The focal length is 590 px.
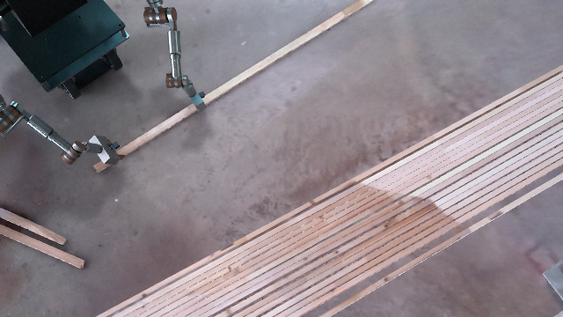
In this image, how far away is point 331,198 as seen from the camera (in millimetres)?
1929

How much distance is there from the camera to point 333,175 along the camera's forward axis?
293.5 cm

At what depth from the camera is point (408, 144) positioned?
3001 millimetres

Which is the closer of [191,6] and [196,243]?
[196,243]

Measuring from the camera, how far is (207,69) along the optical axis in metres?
3.133

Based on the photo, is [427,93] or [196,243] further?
[427,93]

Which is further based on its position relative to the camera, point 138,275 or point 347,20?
point 347,20

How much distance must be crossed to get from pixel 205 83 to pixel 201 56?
0.160m

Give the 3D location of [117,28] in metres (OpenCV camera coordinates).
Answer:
(-0.763, -0.604, 2.763)

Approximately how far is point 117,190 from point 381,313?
138.0cm

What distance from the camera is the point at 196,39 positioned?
125.90 inches

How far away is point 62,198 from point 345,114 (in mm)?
1458

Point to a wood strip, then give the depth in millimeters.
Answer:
(216, 262), 1845 millimeters

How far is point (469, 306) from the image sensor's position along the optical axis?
2.723m

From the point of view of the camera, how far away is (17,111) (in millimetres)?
2566

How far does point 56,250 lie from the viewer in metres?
2.760

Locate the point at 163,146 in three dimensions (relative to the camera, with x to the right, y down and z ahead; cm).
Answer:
(-59.2, -5.9, 297.1)

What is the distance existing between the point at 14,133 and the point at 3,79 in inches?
12.70
